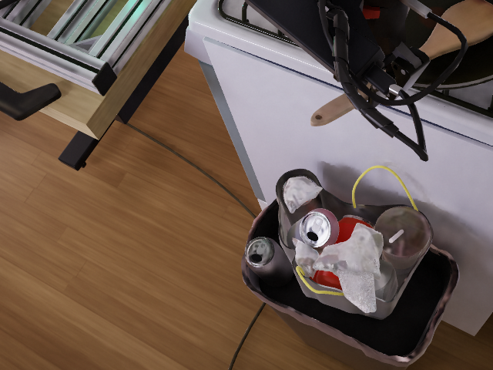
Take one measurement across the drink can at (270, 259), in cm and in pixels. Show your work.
Physical size ≈ 6.3 cm
Opposite edges: (256, 274), (281, 249)
Size in pixels = sqrt((281 - 256)^2 + (274 - 249)^2) = 35 px
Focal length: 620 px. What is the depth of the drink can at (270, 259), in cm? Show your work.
Distance from the camera = focal length * physical size / size in pixels = 620 * 6.3 / 35 = 111.6 cm
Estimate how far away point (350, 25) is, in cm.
48.1
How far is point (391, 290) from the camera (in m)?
1.00
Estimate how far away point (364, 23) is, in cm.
48.2
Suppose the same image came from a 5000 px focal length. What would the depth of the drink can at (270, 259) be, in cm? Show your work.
Distance from the camera = focal length * physical size / size in pixels = 5000 * 6.3 / 35 = 900.0 cm
